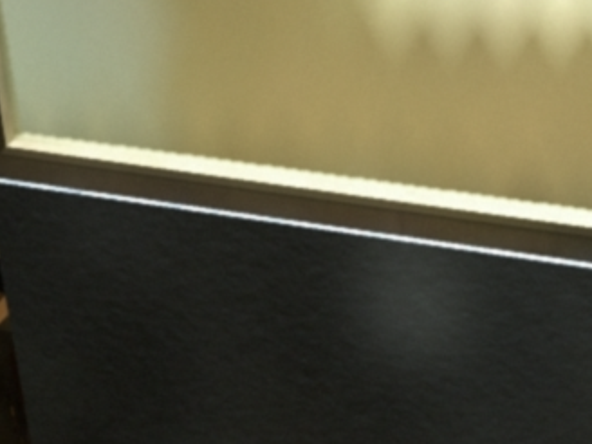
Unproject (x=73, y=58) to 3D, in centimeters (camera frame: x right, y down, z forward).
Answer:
(-15.2, -11.2, 101.4)

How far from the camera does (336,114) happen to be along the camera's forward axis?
96.0 cm

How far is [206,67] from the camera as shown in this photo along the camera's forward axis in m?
0.979

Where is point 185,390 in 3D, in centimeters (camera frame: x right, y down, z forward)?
(-8.4, 12.8, 110.0)

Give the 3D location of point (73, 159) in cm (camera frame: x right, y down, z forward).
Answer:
(-15.7, -4.4, 104.1)

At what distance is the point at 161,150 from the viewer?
102.4 cm

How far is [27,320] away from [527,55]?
1.490 ft

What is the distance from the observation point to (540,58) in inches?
35.01

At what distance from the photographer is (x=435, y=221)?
3.140ft

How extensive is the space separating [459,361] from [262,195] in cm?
17.8

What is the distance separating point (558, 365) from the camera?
0.969m

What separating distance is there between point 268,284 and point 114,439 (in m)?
0.218

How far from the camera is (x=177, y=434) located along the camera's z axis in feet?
3.687

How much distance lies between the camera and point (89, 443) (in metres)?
1.162

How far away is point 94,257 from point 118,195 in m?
0.056

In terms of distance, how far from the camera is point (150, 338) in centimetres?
108.7
